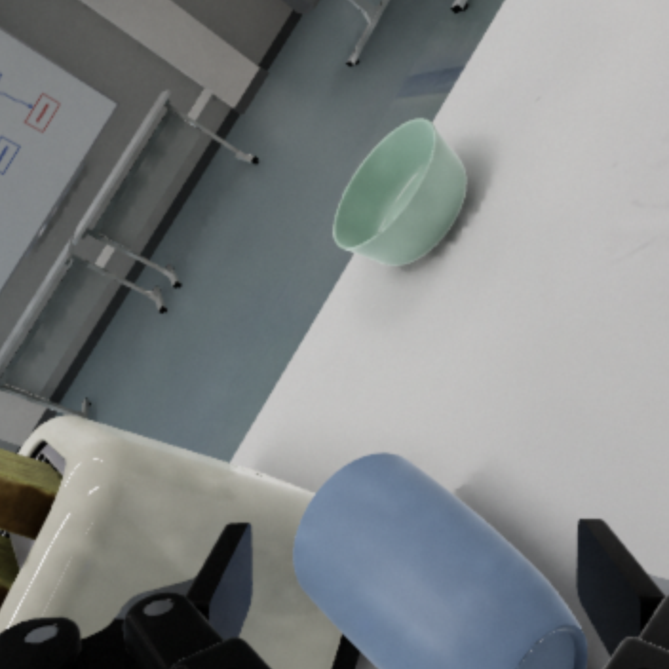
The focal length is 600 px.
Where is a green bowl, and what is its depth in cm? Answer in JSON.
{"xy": [411, 187], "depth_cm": 50.3}
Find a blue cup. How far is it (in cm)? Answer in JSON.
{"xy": [455, 593], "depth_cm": 20.6}
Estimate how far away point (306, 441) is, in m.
0.449
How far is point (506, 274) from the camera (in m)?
0.364
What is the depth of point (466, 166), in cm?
46.4
